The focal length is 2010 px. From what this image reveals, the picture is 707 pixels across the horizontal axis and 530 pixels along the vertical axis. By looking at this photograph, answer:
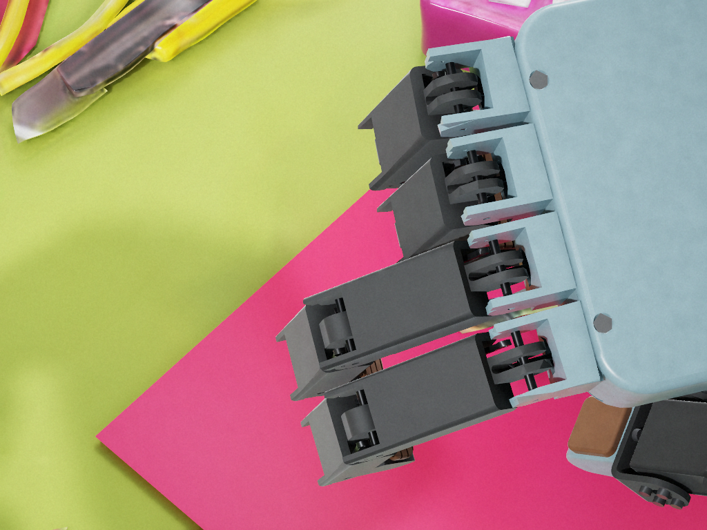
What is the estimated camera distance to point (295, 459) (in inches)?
28.03

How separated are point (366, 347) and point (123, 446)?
195 mm

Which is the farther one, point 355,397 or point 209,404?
point 209,404

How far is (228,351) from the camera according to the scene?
73.6cm

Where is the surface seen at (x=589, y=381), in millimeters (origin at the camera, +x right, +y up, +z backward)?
(61, -30, -518)

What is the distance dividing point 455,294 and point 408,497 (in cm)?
19.0

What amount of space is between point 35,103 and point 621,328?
34.7cm

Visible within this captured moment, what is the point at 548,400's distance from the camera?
725 millimetres

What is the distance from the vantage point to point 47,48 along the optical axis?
80.8 centimetres

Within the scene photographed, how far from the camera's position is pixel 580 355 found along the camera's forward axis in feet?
1.704

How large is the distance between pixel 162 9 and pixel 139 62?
2.4 centimetres

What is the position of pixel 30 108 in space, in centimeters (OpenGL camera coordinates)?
(-12.8, 6.2, -79.5)

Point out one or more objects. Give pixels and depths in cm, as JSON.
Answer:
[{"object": "yellow utility knife", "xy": [141, 24], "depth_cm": 80.9}]

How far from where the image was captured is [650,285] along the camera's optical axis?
20.60 inches

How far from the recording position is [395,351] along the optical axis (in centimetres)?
55.4

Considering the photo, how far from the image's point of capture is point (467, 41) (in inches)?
31.35

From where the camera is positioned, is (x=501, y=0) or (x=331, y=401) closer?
(x=331, y=401)
